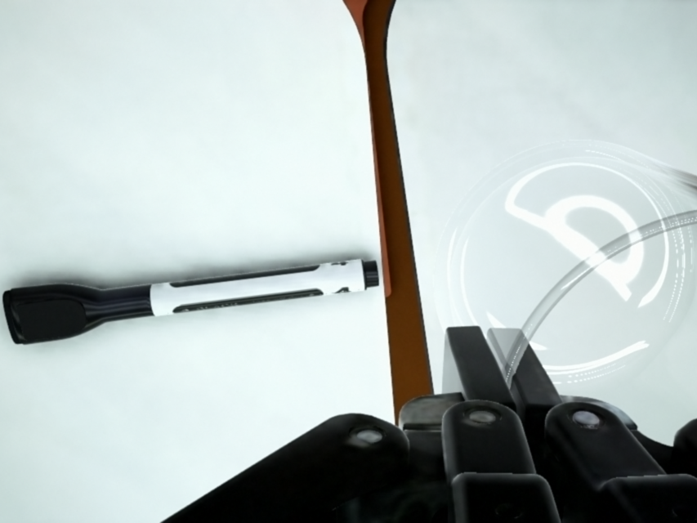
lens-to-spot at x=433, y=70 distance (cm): 25.6
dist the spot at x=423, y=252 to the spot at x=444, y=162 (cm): 3.2
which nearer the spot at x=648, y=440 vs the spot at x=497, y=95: spot at x=648, y=440
